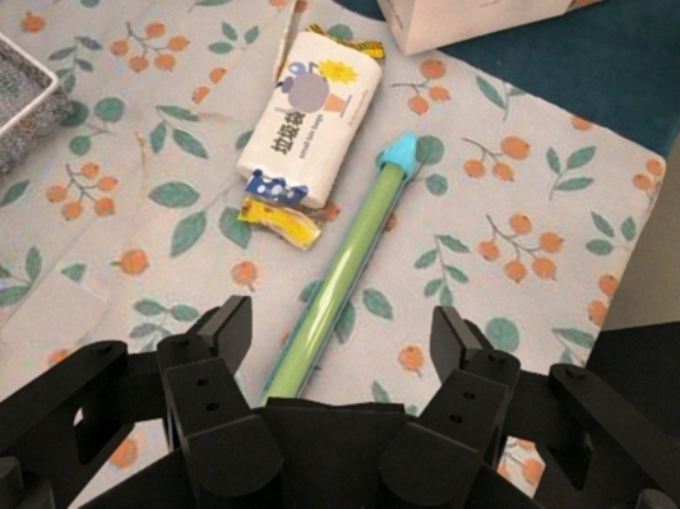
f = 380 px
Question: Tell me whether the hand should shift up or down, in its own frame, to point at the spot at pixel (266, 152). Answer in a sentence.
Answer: To aim directly at the spot at pixel (266, 152), the end effector must shift, in its own frame, up.

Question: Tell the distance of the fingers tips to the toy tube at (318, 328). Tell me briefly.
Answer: 14.8 centimeters, roughly.

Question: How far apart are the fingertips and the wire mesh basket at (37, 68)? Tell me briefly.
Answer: Roughly 40.4 centimeters.

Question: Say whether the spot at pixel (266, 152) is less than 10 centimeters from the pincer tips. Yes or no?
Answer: No.

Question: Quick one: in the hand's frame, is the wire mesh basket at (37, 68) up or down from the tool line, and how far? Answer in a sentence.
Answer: For the arm to point straight at the wire mesh basket at (37, 68), its up/down shift in the gripper's own frame is 14.6 centimeters up.

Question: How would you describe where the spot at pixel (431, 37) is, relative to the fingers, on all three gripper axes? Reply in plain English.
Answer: Looks like 8.7 centimeters to the right, 18.8 centimeters up and 30.2 centimeters forward.

